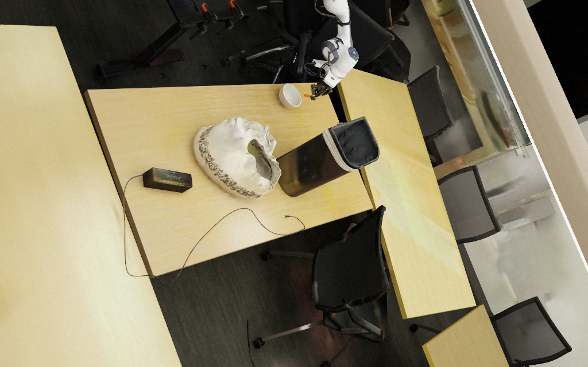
Input: Please tell me the depth of the chair near (358, 302) as seen from the camera. (Unit: metres) Leave out the unit.
Output: 3.17
Input: From the camera's point of view, is the white cloth bag near (223, 157) more than 1.5 metres away? (Y/N)
Output: Y
Input: From the camera, how far is the dark trash bin near (295, 175), in metres? Leave out the unit.
Output: 3.01
Input: What's the camera's distance to the small black box near (155, 174), in metres? Leave out the unit.
Output: 2.48
Input: How far does the camera sit from the small white bowl near (287, 94), in metres? Leave out the unit.
Output: 3.36
Input: Relative to the spot at pixel (317, 94), how far back does the spot at pixel (391, 76) sit, in metres? Leave out the unit.
Output: 1.59
Input: From the camera, how far is the spot at pixel (290, 306), in metres? Leave out the unit.
Output: 3.89
